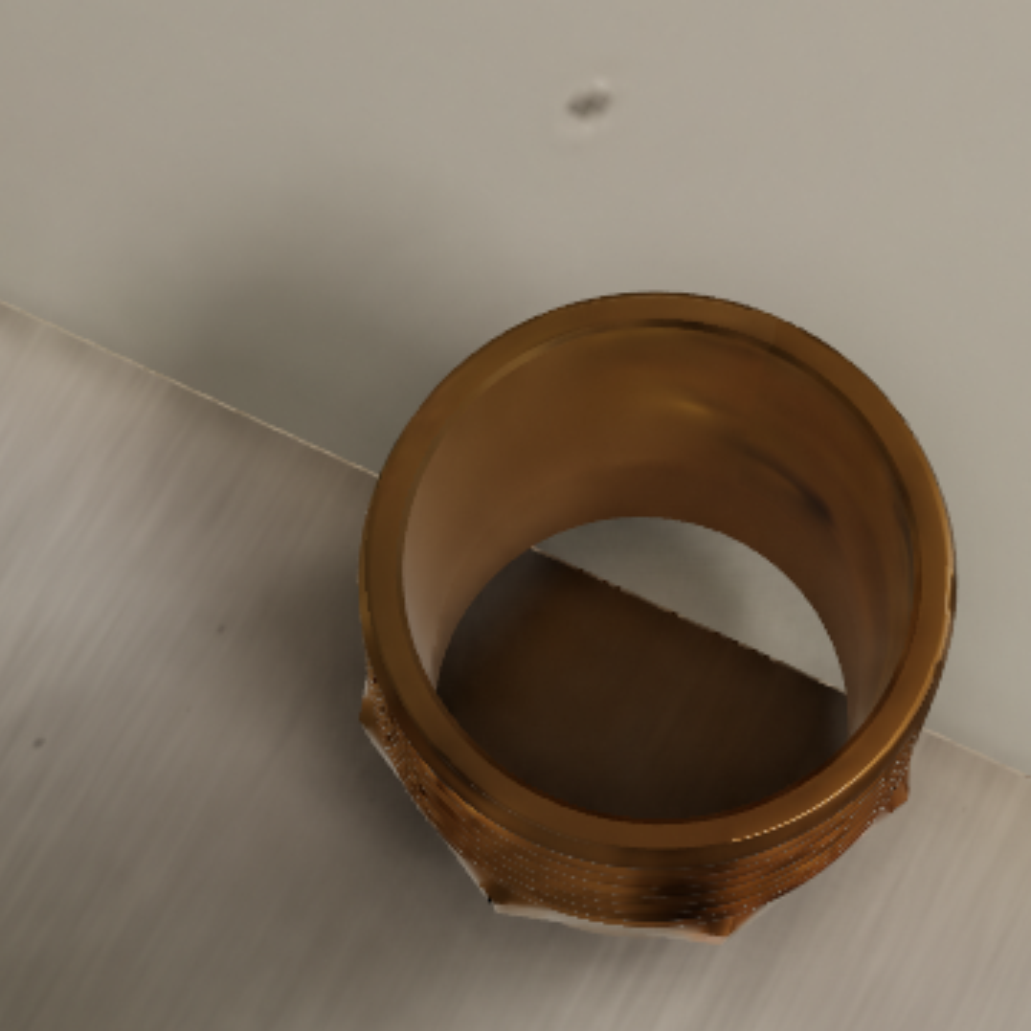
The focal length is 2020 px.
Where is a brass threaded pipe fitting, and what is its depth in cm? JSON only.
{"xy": [667, 446], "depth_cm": 12.6}
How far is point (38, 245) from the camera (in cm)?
16.0
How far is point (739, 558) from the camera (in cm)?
15.5
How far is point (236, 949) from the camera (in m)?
0.14
